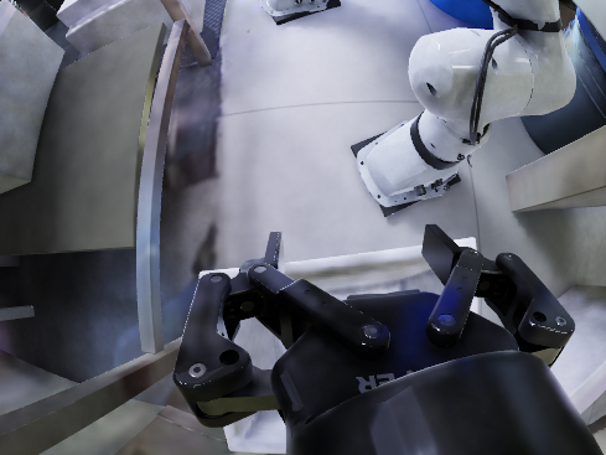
<question>What is the distance between the surface at (99, 96) and the surface at (441, 387), measured point to point?
[1] 3.945 m [2] 1.268 m [3] 2.236 m [4] 0.719 m</question>
<answer>4</answer>
<question>What's the distance to the surface at (99, 96) from the camera position?
[1] 0.766 m [2] 2.061 m [3] 1.256 m [4] 0.467 m</question>
<answer>4</answer>
<question>What's the depth to the surface at (143, 242)?
[1] 0.095 m [2] 0.196 m [3] 0.046 m [4] 0.407 m</question>
<answer>4</answer>
<question>In three-dimensional space, how far apart are the surface at (474, 52) and the surface at (156, 419)?
[1] 0.449 m [2] 0.877 m</question>
<answer>2</answer>
<question>The surface at (430, 351) is how far from the camera?
[1] 0.034 m [2] 0.073 m</question>
<answer>2</answer>
<question>How far does the camera sit from the surface at (441, 387)?
[1] 0.061 m [2] 0.037 m</question>
<answer>2</answer>
<question>Find the depth of the surface at (474, 52).
[1] 0.397 m [2] 1.580 m [3] 0.199 m [4] 0.792 m</question>
<answer>3</answer>
